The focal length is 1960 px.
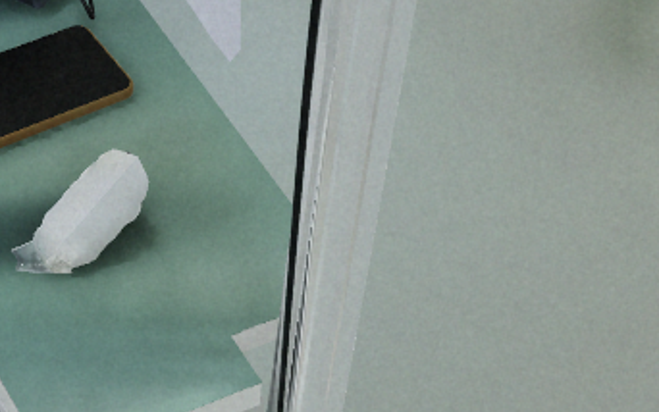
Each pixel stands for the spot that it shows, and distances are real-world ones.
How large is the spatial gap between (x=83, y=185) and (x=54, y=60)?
0.154 meters

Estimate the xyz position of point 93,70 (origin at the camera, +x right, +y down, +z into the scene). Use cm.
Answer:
(-15.8, -9.1, 132.0)

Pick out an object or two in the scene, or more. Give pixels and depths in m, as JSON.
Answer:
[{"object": "black phone", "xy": [68, 72], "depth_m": 1.316}]

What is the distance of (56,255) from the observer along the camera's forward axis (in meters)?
1.197

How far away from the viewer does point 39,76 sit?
1.312 m

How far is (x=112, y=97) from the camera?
130.5 cm

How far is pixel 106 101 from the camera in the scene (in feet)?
4.277

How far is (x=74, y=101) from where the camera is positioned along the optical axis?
1298 millimetres

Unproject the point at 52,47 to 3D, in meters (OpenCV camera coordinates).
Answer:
(-0.187, -0.108, 1.332)

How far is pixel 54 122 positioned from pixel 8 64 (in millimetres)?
61

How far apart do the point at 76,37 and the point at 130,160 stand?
171mm

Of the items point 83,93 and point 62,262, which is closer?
point 62,262

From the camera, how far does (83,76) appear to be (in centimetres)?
131.5

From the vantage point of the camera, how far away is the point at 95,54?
4.364 ft

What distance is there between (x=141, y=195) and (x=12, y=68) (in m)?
0.167

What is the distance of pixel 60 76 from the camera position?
131.3 cm
